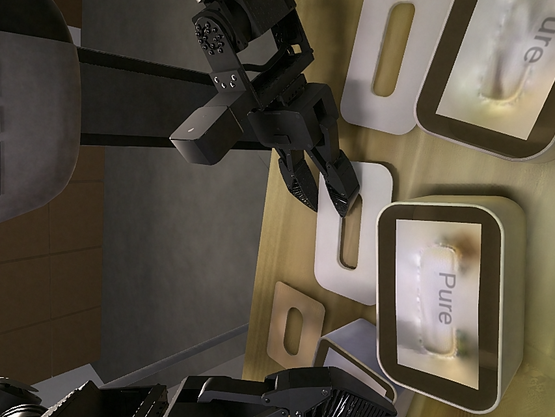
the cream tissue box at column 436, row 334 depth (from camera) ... 33.7 centimetres
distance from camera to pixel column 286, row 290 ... 56.3 centimetres
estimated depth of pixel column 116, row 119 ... 60.6 centimetres
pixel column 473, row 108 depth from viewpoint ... 29.9 centimetres
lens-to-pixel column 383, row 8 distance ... 41.7 centimetres
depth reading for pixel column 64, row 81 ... 34.0 centimetres
